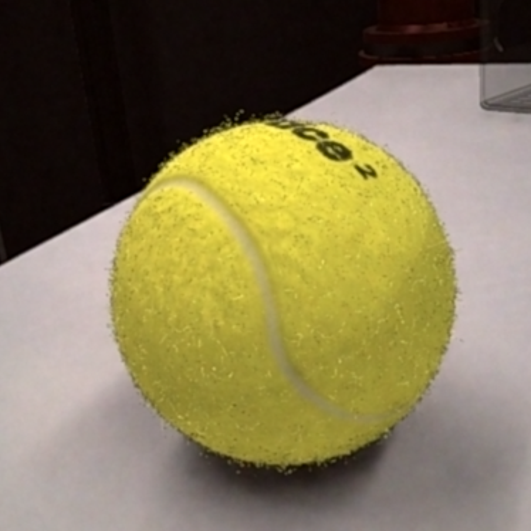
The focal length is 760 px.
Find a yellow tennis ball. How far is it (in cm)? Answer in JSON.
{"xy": [313, 321], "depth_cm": 11.5}
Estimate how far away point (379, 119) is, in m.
0.44
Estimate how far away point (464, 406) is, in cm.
16.9
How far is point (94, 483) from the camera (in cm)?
15.5
